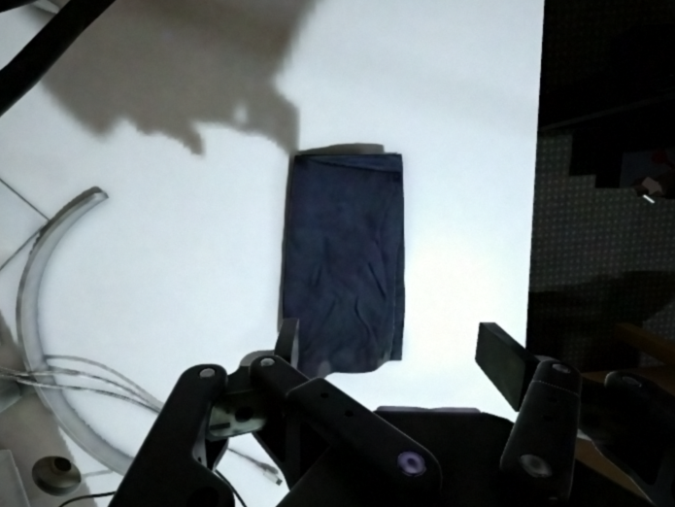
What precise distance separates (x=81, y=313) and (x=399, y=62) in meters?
0.481

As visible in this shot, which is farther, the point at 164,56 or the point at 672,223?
the point at 672,223

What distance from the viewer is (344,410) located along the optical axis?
0.262 ft

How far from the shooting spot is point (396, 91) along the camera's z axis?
0.352 m

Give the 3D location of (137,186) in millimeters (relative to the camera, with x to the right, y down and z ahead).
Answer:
(-231, -77, 361)

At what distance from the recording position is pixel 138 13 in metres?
0.325

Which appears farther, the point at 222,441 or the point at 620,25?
the point at 620,25

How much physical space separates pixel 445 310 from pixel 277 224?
237 mm

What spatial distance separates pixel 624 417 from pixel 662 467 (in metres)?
0.015

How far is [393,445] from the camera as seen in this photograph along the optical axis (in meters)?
0.070

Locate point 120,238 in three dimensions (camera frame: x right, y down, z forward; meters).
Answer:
(-0.258, -0.018, 0.373)

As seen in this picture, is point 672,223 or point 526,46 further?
point 672,223

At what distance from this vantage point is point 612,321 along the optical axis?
131.0cm

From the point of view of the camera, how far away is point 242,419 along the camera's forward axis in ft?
0.332

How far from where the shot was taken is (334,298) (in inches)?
14.21

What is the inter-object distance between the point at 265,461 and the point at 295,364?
399mm

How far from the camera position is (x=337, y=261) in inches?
14.06
